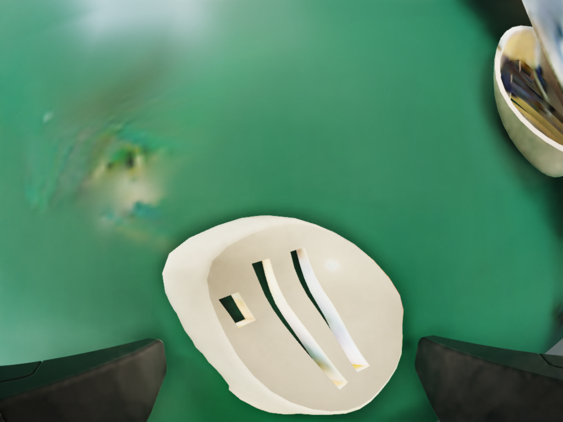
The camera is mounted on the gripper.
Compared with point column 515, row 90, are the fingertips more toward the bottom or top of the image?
bottom
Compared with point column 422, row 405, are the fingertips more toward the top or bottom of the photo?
top
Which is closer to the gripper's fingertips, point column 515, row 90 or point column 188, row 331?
point column 188, row 331
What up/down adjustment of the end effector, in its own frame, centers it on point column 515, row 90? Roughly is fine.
up 9 cm
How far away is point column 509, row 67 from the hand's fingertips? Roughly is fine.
about 13 cm
